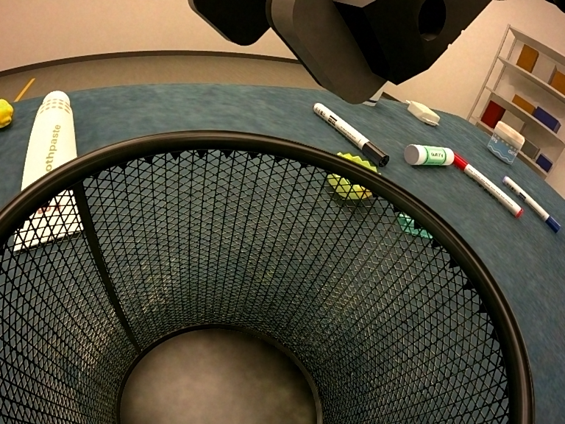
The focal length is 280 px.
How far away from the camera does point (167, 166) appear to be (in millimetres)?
206

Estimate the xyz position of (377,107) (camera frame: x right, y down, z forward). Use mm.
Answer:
(188, -207, 511)

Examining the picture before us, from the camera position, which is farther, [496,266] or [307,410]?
[496,266]

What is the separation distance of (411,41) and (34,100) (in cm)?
42.3

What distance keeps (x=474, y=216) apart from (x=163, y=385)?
0.329m

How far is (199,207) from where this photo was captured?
181 millimetres

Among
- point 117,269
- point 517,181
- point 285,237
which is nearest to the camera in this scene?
point 117,269

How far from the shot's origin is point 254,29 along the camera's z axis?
6.2 centimetres

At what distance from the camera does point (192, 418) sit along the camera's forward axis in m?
0.085

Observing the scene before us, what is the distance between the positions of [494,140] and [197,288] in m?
0.734

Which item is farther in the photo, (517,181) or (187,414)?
(517,181)

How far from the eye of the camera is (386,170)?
0.294m

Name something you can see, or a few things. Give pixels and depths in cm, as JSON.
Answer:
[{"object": "black-capped marker", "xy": [343, 125], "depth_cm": 33.1}, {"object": "red-capped marker", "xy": [480, 177], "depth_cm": 35.0}, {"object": "black pen cup", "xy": [204, 364], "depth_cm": 10.4}, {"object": "blue-capped marker", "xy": [544, 214], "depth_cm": 34.6}, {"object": "jar", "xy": [508, 154], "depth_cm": 51.9}]

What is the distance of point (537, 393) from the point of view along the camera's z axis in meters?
0.113

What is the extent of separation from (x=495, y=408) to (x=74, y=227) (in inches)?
10.81

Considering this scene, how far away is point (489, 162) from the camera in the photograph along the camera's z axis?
1.604 ft

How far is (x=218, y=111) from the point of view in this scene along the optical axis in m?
0.307

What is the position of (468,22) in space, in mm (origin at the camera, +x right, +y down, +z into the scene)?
(28, -29, 29)
